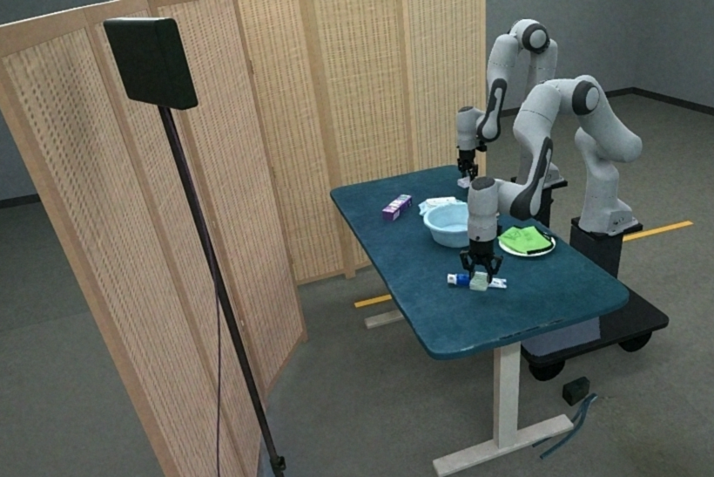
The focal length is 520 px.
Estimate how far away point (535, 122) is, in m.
1.542
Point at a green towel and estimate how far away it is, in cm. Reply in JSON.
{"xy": [528, 242], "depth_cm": 195.3}
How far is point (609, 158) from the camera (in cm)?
183.3
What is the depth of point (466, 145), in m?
2.293
